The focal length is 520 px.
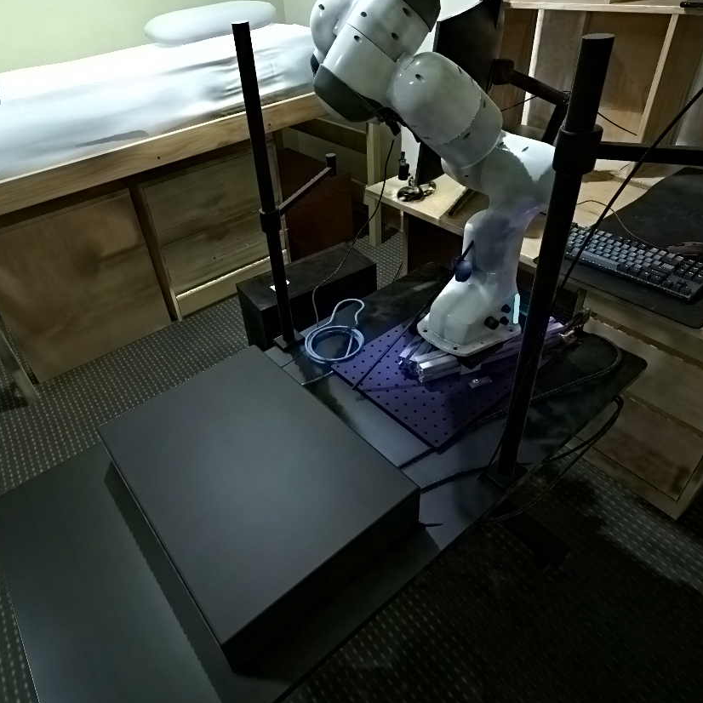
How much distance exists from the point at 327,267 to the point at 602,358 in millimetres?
1112

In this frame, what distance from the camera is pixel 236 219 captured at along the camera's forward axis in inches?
97.68

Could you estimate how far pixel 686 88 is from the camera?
1651 mm

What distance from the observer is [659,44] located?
5.513 ft

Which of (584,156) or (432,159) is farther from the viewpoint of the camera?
(432,159)

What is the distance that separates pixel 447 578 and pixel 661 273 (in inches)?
38.74

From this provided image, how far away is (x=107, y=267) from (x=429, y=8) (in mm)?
1897

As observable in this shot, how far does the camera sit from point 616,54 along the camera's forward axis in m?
1.781

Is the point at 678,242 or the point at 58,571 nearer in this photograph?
the point at 58,571

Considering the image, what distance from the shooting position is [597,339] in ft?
3.921

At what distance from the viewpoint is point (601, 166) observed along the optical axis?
1.800m

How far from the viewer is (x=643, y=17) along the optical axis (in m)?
1.676

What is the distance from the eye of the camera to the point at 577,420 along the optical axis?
3.346ft

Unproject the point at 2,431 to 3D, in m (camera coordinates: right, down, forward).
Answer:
(-1.451, 0.327, 2.028)

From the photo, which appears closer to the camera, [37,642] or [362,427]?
[37,642]

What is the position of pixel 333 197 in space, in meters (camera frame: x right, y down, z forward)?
(-0.112, -0.865, 2.853)

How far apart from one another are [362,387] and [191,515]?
44.1 centimetres
